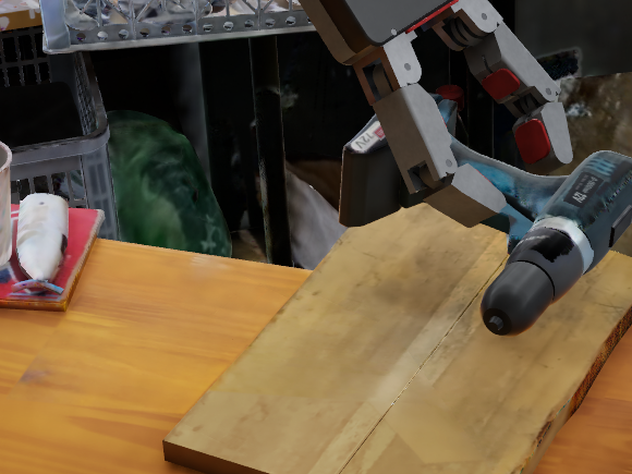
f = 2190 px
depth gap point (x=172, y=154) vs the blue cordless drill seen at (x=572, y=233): 0.88 metres
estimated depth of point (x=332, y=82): 2.50 metres
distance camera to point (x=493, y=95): 1.70 metres
